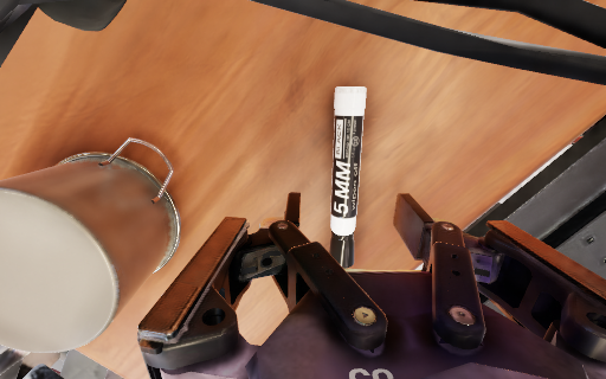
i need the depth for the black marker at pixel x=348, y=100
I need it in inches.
It's roughly 6.1 in from the lens.

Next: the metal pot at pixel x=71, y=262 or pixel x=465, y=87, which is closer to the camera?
The metal pot at pixel x=71, y=262 is nearer the lens.

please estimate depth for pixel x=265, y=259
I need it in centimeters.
Close to 11.7 cm.

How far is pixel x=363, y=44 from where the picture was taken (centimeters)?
That's 16.3 cm.

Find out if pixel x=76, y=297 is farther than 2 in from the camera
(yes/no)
yes

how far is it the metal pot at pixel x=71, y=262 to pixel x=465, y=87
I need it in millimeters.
That's roughly 231 mm.

